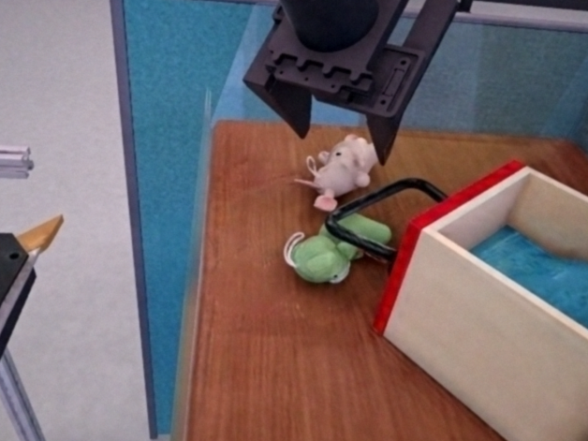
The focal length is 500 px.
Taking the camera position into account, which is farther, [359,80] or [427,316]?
[359,80]

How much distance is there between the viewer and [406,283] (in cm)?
27.5

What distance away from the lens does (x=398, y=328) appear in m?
0.294

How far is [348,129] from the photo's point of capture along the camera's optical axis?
51.2 cm

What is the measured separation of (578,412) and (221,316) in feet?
0.632

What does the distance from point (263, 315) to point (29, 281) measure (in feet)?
0.503

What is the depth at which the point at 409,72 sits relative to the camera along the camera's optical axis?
314 millimetres

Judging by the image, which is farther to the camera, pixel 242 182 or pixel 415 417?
pixel 242 182

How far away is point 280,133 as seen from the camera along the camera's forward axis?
1.610ft

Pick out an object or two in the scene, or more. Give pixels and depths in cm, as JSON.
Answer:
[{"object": "green plush toy", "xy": [322, 266], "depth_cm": 30.8}, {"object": "wooden drawer", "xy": [531, 347], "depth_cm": 22.9}]

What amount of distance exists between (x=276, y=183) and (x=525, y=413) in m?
0.253

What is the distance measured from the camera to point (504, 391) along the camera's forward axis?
0.822 ft

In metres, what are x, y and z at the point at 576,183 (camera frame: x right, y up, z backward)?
(0.271, 0.036, -0.478)

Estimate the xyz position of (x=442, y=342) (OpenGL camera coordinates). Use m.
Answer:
(0.081, -0.066, -0.271)

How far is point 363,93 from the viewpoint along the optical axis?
0.309 metres

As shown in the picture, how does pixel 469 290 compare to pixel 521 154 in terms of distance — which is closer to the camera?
pixel 469 290

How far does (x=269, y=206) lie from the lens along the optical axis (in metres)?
0.397

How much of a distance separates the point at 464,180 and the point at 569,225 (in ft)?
0.524
